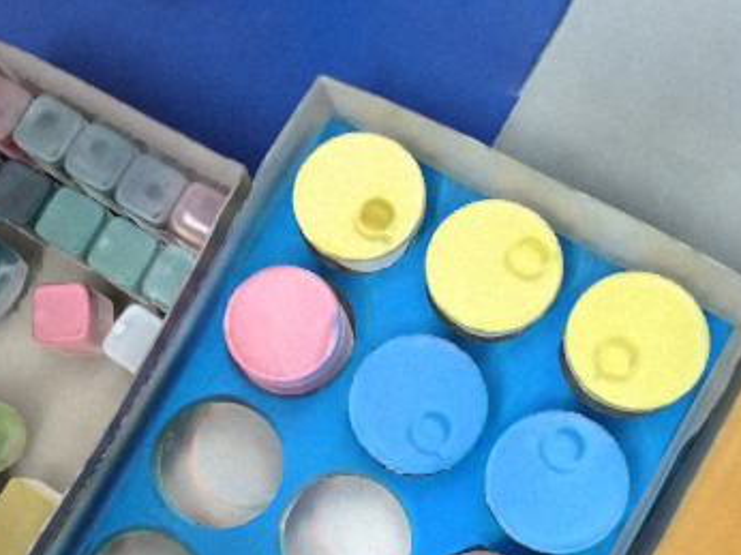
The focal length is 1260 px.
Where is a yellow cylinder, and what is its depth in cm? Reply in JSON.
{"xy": [649, 331], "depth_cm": 43.2}
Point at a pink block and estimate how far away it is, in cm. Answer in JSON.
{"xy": [76, 305], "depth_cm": 47.8}
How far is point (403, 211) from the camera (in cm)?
45.1
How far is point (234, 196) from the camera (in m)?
0.443
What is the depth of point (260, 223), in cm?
47.4
